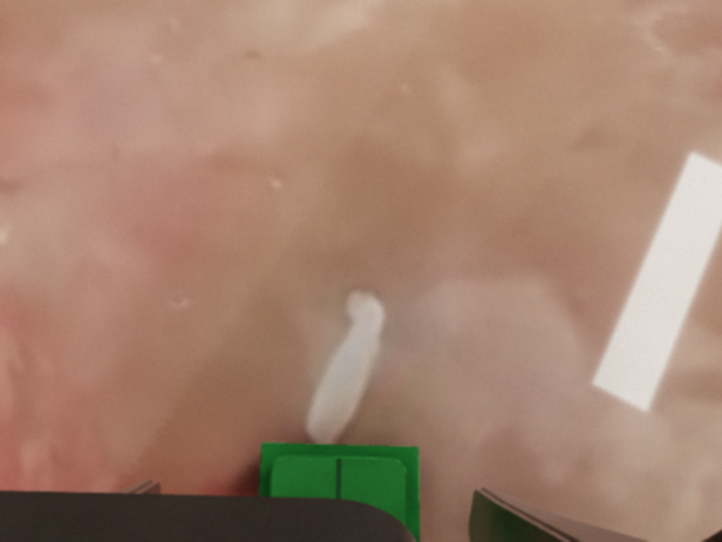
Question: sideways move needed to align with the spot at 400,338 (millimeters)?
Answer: Right: 19 mm

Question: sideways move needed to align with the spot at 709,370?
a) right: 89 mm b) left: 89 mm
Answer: a

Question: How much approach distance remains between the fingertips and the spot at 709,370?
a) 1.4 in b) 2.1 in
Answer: a

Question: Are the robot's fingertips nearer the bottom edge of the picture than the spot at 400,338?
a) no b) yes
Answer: b

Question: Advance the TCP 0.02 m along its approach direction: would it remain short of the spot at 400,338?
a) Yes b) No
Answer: a

